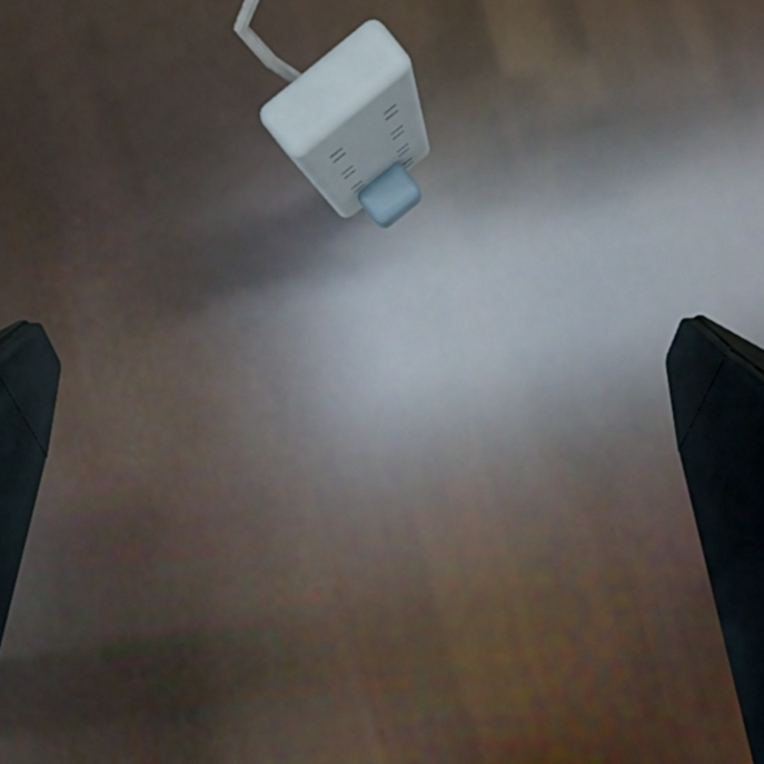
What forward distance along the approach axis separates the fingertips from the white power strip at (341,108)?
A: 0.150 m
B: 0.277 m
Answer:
B: 0.277 m
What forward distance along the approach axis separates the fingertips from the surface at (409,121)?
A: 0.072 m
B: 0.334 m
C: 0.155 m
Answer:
B: 0.334 m
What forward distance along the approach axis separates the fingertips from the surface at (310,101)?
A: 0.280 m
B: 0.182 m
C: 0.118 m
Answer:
A: 0.280 m
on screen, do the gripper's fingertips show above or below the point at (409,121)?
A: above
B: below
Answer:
B: below
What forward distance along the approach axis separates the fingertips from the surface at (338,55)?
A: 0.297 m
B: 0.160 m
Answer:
A: 0.297 m
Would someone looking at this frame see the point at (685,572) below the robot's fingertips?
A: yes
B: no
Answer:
A: yes
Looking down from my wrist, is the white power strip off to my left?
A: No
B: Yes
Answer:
B: Yes
